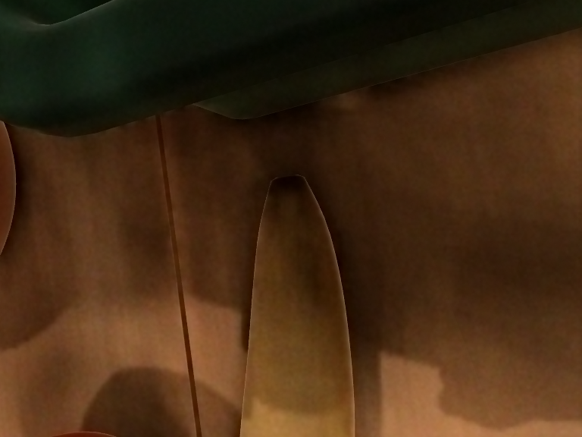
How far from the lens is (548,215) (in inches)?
4.01

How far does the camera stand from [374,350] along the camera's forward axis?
4.54 inches

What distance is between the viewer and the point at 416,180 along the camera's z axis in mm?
112

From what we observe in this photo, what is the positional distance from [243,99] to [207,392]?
9.1 centimetres

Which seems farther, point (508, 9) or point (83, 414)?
point (83, 414)

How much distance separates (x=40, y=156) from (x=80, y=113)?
0.12 metres

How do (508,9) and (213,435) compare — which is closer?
(508,9)

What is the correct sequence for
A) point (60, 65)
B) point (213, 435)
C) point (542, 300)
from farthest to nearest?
point (213, 435), point (542, 300), point (60, 65)

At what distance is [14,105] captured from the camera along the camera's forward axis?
0.203ft

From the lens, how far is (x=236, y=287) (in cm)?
12.9

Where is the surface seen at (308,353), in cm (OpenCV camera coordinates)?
(0.4, 3.1, 9.5)

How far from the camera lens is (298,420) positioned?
0.308 feet

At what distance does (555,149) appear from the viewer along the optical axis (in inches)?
4.00

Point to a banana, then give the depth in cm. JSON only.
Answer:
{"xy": [314, 356], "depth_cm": 9.5}

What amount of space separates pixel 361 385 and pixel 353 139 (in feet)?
0.23

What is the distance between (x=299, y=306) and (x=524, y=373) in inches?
2.33

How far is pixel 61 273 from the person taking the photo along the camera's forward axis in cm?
15.3

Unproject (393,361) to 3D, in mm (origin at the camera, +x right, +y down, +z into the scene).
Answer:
(28, 39, 114)
